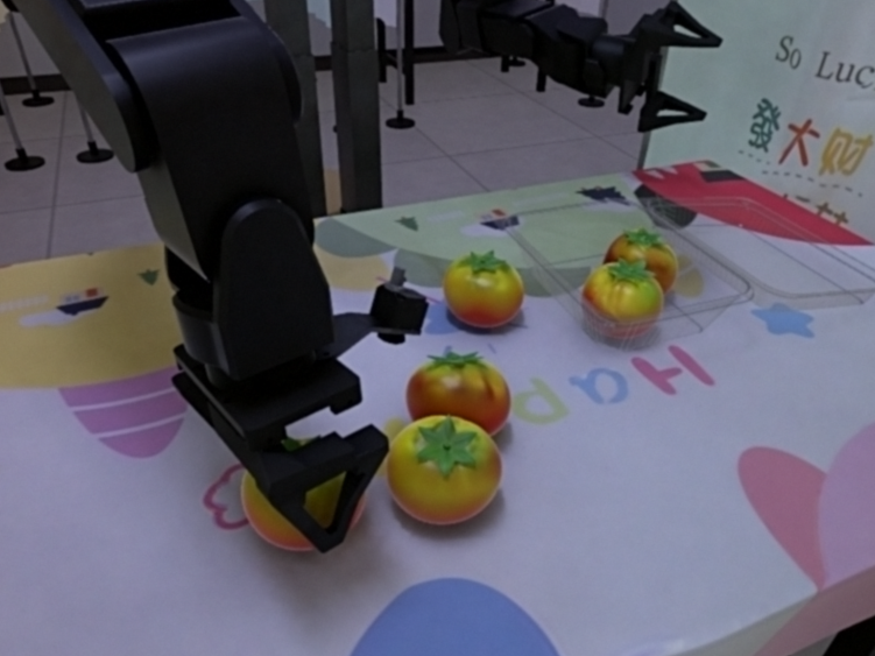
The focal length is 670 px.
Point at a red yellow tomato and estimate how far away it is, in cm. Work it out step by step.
Position in the image: (449, 452)
Endpoints: (385, 469), (502, 469)
Apparent size = 502 − 385 = 117 px
Physical size ≈ 7.3 cm
Depth = focal length × physical size ÷ apparent size = 670 × 7.3 ÷ 117 = 41.8 cm
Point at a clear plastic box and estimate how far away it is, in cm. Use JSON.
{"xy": [721, 258], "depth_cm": 64.7}
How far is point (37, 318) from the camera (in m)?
0.62
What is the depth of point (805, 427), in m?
0.53
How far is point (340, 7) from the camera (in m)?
0.93
